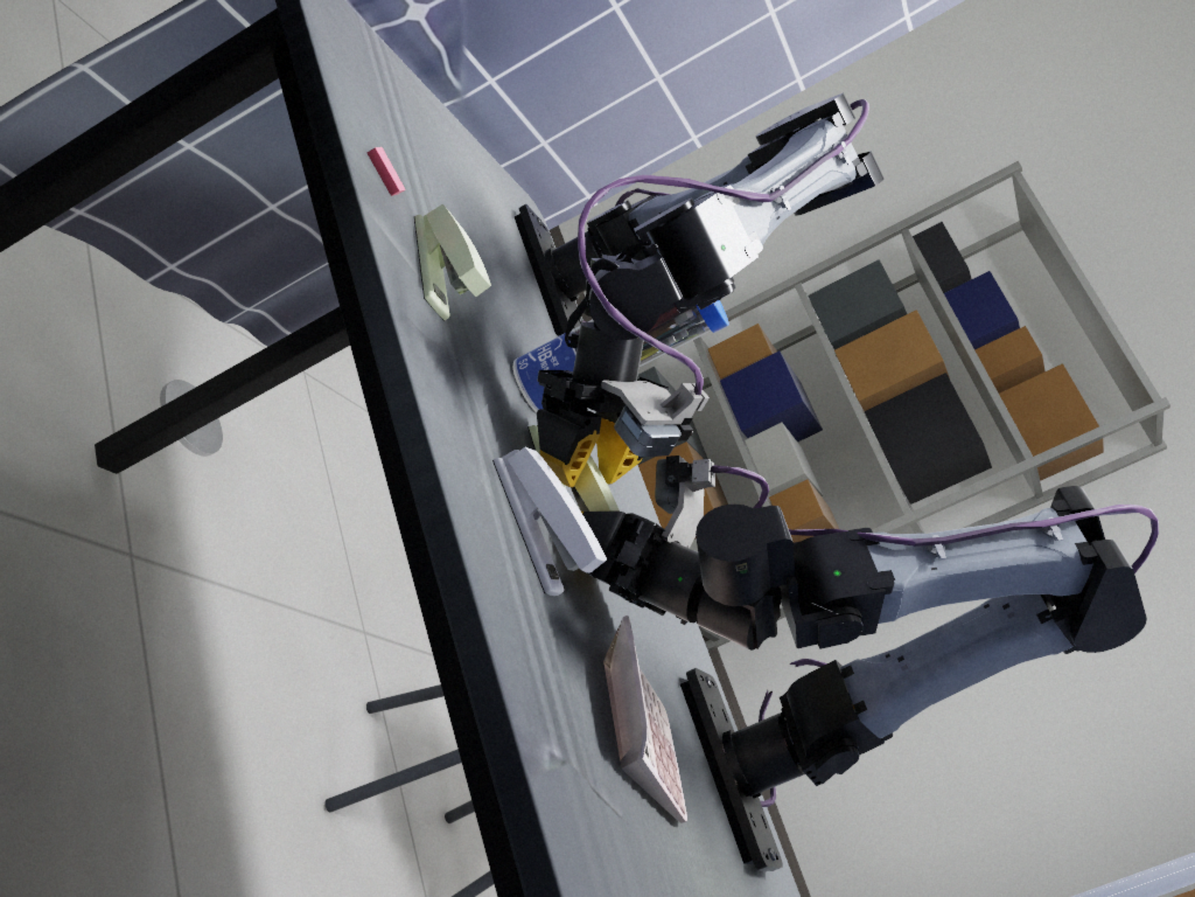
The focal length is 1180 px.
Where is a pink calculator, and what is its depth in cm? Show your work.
Position in the image: (662, 771)
Endpoints: (620, 623), (656, 800)
Size in pixels = √((656 − 620)² + (800 − 623)²) = 181 px
True size ≈ 14.4 cm
Distance from the camera = focal length × true size ÷ size in pixels = 1180 × 14.4 ÷ 181 = 93.9 cm
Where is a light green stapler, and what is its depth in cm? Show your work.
Position in the image: (434, 247)
Endpoints: (420, 272), (473, 246)
Size in pixels = √((473 − 420)² + (272 − 246)²) = 59 px
True size ≈ 5.3 cm
Distance from the camera = focal length × true size ÷ size in pixels = 1180 × 5.3 ÷ 59 = 106.0 cm
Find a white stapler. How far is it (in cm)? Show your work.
Position in the image: (571, 532)
Endpoints: (516, 449), (573, 571)
Size in pixels = √((573 − 516)² + (571 − 449)²) = 135 px
True size ≈ 11.0 cm
Distance from the camera = focal length × true size ÷ size in pixels = 1180 × 11.0 ÷ 135 = 96.1 cm
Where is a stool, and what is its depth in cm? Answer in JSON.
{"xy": [333, 806], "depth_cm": 184.7}
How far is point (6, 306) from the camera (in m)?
1.699
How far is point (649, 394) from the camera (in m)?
0.999
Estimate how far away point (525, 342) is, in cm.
124.1
